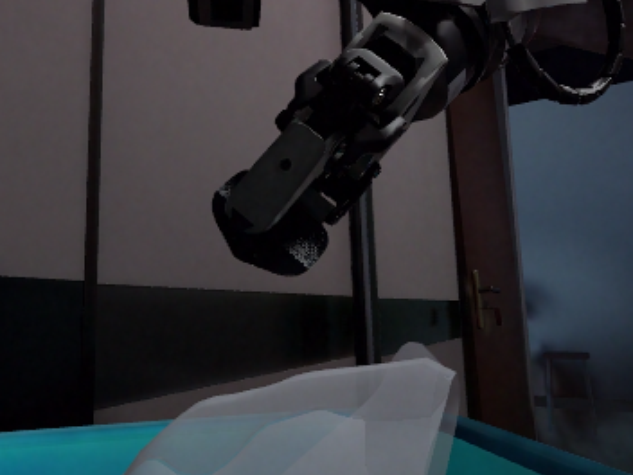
Is the point at (105, 177) nearer to the camera than the point at (441, 89), or the other way round? The point at (441, 89) is in front.
Which is nearest the camera out of the point at (47, 94) and the point at (457, 366)? Pretty sure it's the point at (47, 94).
Report the depth value at the point at (196, 99). I need it in centimeters. The depth is 61.2 cm.
What is the depth value of the point at (211, 234) in centimeters? The point at (211, 234) sits about 61.2 cm away.
What's the range from the camera to the point at (67, 236) in centimeters? Looks like 38.7 cm.
